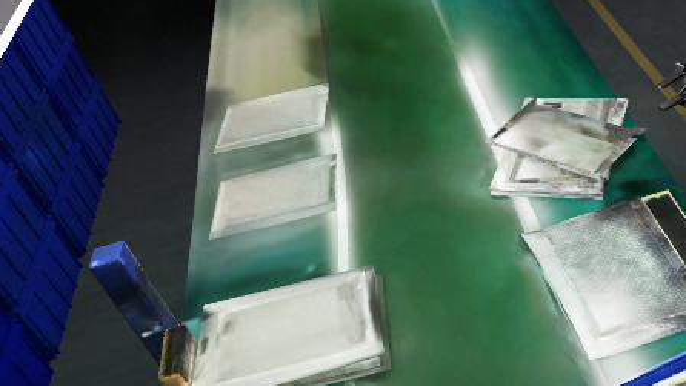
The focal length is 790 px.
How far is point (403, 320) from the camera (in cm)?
177.7
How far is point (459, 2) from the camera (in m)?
2.90
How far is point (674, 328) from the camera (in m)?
1.57
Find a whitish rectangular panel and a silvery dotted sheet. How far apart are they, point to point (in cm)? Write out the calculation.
Whitish rectangular panel: pixel (574, 151), depth ≈ 203.0 cm
Silvery dotted sheet: pixel (586, 257), depth ≈ 178.0 cm
Gap in the image plane ≈ 26.4 cm
Depth gap = 203.0 - 178.0 = 25.0 cm
Straight-line distance = sqrt(gap in the image plane^2 + depth gap^2) = sqrt(26.4^2 + 25.0^2) = 36.4 cm
